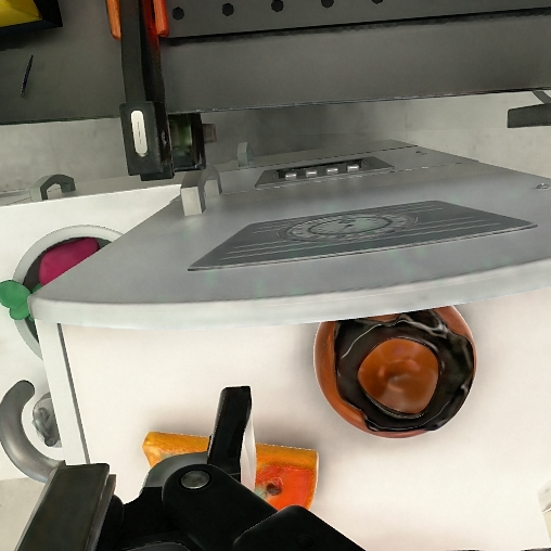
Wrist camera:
the grey panel at [435, 208] lateral offset from the fingertips	Right by 1.4 inches.
L/R of the black orange clamp at [145, 148] w.r.t. gripper	Left.
L/R of the spot at [190, 7] w.r.t. gripper	Left.
Gripper-view vertical move to the grey panel at [435, 208]	Up.
finger alignment to the spot at [67, 103]	Left by 6.1 inches and up by 3.1 inches.
end effector lateral offset to the spot at [447, 341]	Right by 0.8 inches.
remaining stroke from the fingertips to the black orange clamp at [145, 148]	5.4 inches.
